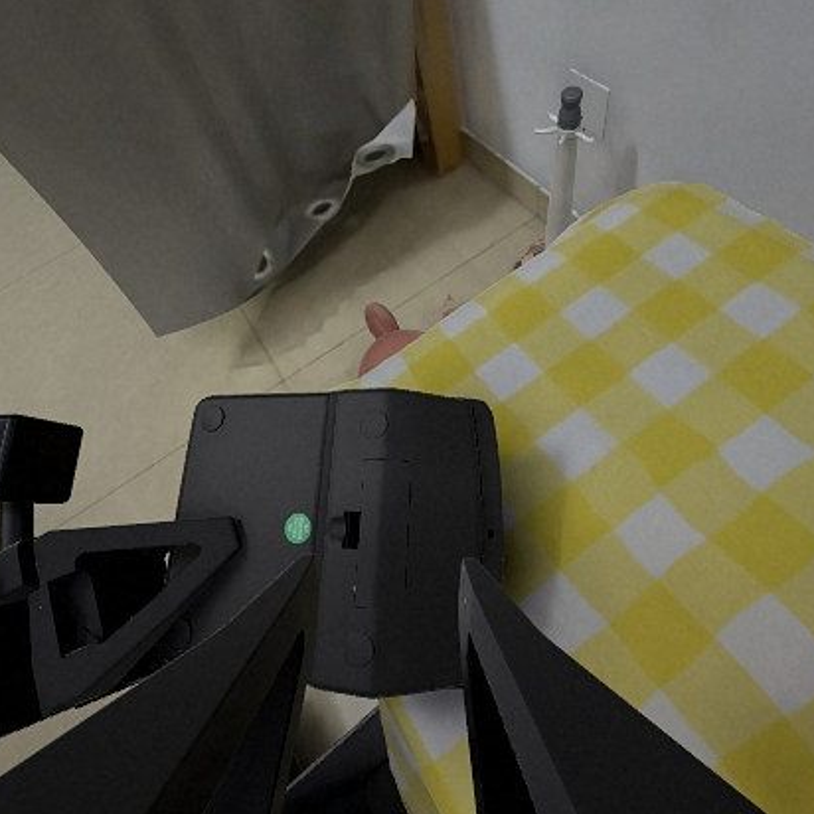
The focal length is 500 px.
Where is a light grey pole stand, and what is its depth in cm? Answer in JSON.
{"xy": [560, 222], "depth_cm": 89.7}
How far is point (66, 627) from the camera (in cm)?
19.8
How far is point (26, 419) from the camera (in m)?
0.248
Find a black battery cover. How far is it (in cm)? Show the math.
Location: (376, 591)
Endpoints: (374, 608), (380, 460)
Size in pixels = √((380 − 374)² + (608 − 460)²) = 148 px
Real size ≈ 5.4 cm
Depth = focal length × real size ÷ size in pixels = 500 × 5.4 ÷ 148 = 18.2 cm
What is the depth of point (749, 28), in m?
0.553
